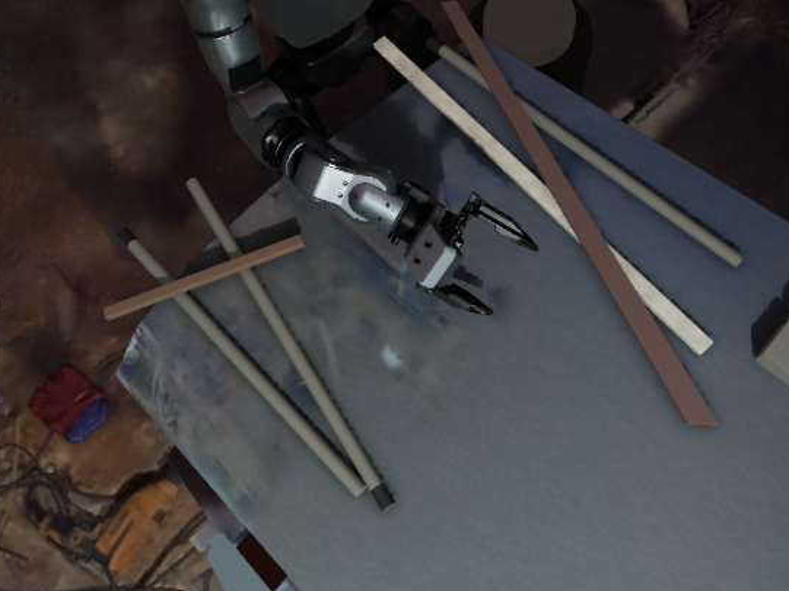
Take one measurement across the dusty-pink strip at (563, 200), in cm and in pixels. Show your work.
True size ≈ 60.4 cm
Edges: (441, 2), (702, 424)
Size in the image = √((702 - 441)² + (424 - 2)²) = 496 px
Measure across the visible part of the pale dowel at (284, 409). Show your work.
True size ≈ 30.9 cm
Edges: (178, 295), (361, 491)
Size in the image = √((361 - 178)² + (491 - 295)²) = 268 px
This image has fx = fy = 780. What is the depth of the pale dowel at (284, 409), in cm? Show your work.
Depth = focal length × true size / size in the image = 780 × 30.9 / 268 = 89.9 cm
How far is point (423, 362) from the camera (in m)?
0.875
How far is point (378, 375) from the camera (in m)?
0.874
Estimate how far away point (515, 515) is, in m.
0.795
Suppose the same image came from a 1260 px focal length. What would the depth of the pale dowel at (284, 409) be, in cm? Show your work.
Depth = focal length × true size / size in the image = 1260 × 30.9 / 268 = 145.3 cm
